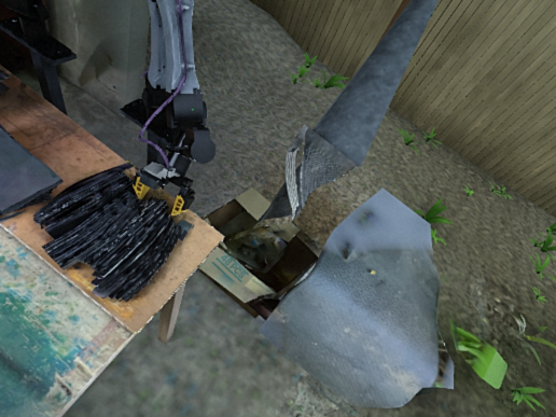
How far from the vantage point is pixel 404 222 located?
64.83 inches

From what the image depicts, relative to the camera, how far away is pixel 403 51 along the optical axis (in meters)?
0.954

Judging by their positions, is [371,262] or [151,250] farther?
[371,262]

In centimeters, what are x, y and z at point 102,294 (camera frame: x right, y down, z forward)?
(-34.3, 17.0, 60.9)

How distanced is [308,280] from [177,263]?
24.52 inches

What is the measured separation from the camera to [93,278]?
25.59 inches

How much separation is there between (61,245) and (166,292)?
0.227 meters

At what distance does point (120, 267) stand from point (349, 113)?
28.78 inches

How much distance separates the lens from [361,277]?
1268 millimetres

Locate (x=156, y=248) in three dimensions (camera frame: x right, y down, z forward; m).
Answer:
(-0.272, 0.091, 0.703)

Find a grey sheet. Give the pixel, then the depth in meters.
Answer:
(341, 325), 1.214 meters

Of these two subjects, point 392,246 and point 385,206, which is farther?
point 385,206

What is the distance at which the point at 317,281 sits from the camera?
4.003ft

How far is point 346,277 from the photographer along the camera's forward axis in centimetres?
124.7

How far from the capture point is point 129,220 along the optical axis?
709 millimetres

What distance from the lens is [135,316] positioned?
0.633 metres

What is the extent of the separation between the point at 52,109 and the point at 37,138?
0.380ft
